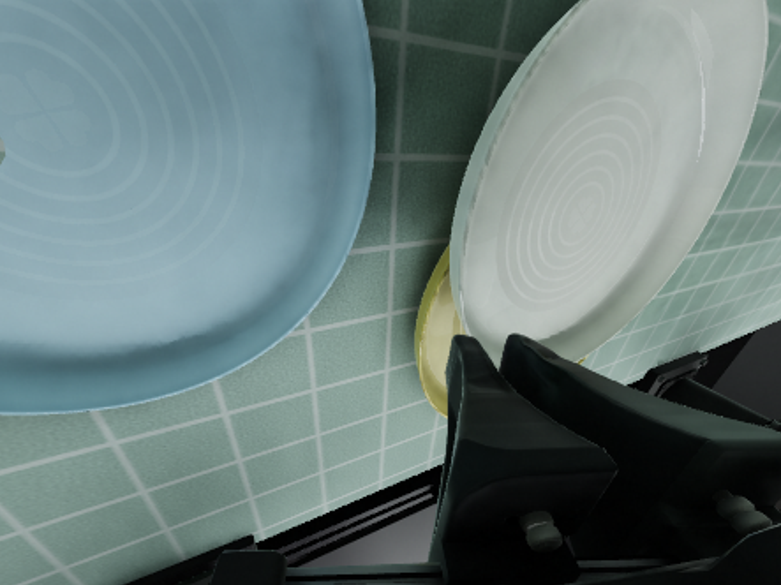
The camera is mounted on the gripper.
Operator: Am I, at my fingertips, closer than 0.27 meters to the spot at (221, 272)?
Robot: Yes.
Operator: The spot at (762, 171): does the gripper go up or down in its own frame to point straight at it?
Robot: Up.
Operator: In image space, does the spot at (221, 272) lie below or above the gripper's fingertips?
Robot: Above.
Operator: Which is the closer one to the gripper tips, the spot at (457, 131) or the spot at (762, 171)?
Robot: The spot at (457, 131).
